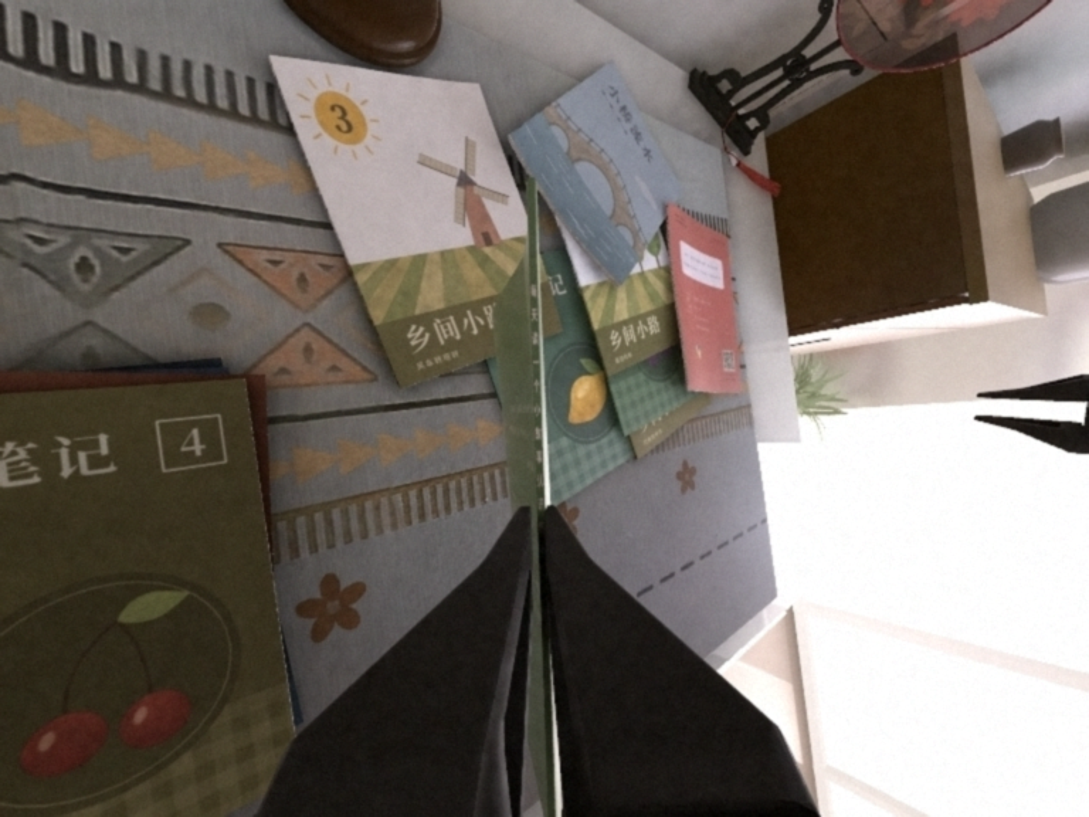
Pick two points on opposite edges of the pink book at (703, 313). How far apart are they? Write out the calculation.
Physical size: about 22.5 cm
Edges: (695, 220), (711, 391)
Size in pixels = sqrt((711 - 695)^2 + (391 - 220)^2) = 172 px
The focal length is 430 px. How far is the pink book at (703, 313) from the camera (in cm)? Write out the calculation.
Distance = focal length * physical size / size in pixels = 430 * 22.5 / 172 = 56.2 cm
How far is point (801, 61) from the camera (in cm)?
55.1
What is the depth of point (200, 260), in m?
0.255
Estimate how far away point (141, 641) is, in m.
0.210
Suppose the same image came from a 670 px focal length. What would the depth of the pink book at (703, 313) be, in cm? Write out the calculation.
Distance = focal length * physical size / size in pixels = 670 * 22.5 / 172 = 87.6 cm
